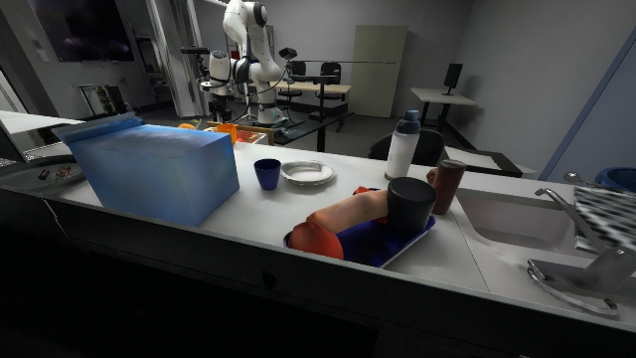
Which is the far one, the blue box near (x=156, y=178) or the white plate near (x=290, y=168)?
1. the white plate 2. the blue box

1. the white plate

Which is the far one, the white bottle near (x=399, y=168) or the dark red cylinder near (x=446, y=181)?
1. the dark red cylinder 2. the white bottle

2. the white bottle

Which is the far one, the black cylinder near (x=411, y=203) or the spot at (x=55, y=169)?
1. the black cylinder near (x=411, y=203) 2. the spot at (x=55, y=169)

2. the spot at (x=55, y=169)

Which is the far one, the spot at (x=221, y=341) or the spot at (x=389, y=207)?
1. the spot at (x=389, y=207) 2. the spot at (x=221, y=341)

2. the spot at (x=221, y=341)

Which is the far one, the spot at (x=531, y=290) or the blue cup near (x=266, y=167)?
1. the blue cup near (x=266, y=167) 2. the spot at (x=531, y=290)

1. the blue cup near (x=266, y=167)

Which is the far one, the spot at (x=92, y=181) or the spot at (x=475, y=210)?
1. the spot at (x=475, y=210) 2. the spot at (x=92, y=181)

1. the spot at (x=475, y=210)

Does the spot at (x=100, y=167) lie beyond 110 centimeters of the camera?
1. No 2. Yes

1. No

